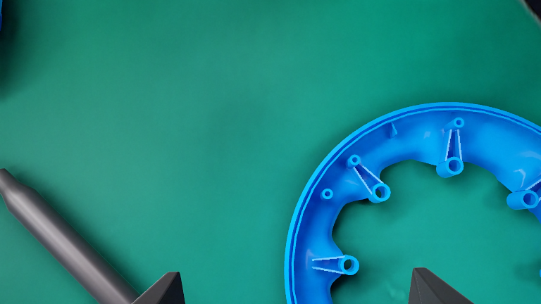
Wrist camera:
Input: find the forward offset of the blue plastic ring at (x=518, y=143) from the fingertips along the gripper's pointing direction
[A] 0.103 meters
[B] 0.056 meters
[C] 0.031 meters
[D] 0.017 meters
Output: A
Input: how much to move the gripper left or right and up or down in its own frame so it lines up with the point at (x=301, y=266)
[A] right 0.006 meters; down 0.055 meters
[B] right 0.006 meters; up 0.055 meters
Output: A
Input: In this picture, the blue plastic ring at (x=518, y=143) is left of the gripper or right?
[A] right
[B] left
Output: A
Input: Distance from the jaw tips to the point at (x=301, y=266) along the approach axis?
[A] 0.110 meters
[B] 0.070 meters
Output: B
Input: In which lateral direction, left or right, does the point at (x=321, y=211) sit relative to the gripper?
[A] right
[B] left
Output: A
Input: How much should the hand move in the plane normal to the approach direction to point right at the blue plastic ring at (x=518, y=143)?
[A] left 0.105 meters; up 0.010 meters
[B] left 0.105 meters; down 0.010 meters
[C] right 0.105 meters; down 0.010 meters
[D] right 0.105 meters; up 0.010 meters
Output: C
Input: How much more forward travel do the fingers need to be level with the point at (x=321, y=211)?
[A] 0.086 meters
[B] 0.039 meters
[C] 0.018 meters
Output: A
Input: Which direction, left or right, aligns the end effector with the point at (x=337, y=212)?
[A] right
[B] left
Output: A
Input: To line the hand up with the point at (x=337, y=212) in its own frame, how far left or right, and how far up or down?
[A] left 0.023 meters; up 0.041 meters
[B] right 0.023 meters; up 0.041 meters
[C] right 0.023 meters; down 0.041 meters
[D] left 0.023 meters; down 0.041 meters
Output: C
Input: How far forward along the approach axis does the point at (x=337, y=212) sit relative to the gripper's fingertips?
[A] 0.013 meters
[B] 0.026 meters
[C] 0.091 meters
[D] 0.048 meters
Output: C
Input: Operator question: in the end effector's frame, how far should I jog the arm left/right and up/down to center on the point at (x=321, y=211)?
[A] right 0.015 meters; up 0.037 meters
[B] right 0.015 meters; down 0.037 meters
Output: B
